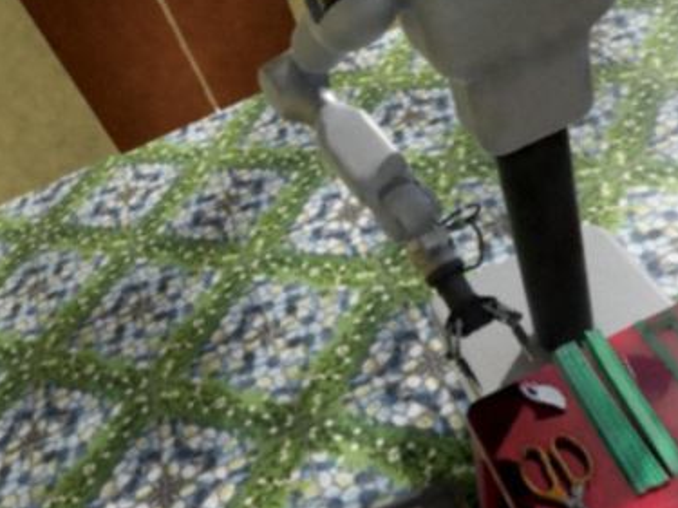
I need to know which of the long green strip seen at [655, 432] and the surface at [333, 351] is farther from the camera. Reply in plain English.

The surface at [333, 351] is the farther one.

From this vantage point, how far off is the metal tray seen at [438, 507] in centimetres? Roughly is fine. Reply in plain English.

Estimated at 160 centimetres.

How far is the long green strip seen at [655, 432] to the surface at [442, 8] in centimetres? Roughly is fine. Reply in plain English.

I get 68 centimetres.

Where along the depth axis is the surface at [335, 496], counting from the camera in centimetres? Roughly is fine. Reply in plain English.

The depth is 172 centimetres.

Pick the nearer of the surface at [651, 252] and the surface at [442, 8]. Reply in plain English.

The surface at [442, 8], by the look of it.

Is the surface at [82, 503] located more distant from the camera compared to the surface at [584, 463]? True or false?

true

